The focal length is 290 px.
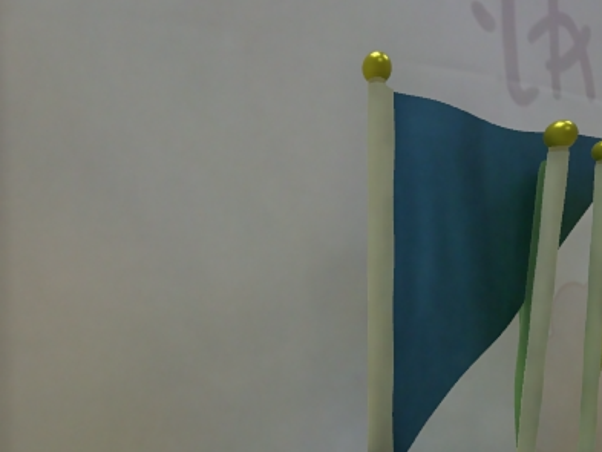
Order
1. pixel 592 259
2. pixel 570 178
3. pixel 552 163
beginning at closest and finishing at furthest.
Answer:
1. pixel 552 163
2. pixel 592 259
3. pixel 570 178

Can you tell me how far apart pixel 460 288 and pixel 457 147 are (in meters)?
0.055

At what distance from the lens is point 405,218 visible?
0.093m

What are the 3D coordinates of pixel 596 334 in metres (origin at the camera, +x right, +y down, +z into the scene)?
(0.129, 0.047, 0.096)

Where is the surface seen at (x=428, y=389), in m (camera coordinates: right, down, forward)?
(0.050, 0.061, 0.098)

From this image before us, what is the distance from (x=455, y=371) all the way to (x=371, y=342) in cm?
4.5

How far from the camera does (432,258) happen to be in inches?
3.79

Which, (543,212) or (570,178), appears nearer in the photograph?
(543,212)

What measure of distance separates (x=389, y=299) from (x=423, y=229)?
0.028 meters

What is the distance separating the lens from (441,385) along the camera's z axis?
0.100 metres

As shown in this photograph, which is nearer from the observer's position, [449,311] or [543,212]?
[543,212]

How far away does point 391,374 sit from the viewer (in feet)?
0.304

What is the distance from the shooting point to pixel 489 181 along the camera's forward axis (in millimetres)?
105

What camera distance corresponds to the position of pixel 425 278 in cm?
9.6

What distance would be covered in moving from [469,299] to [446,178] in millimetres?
50

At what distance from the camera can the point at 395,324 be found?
0.094 m

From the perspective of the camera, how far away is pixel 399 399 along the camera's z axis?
3.73 inches

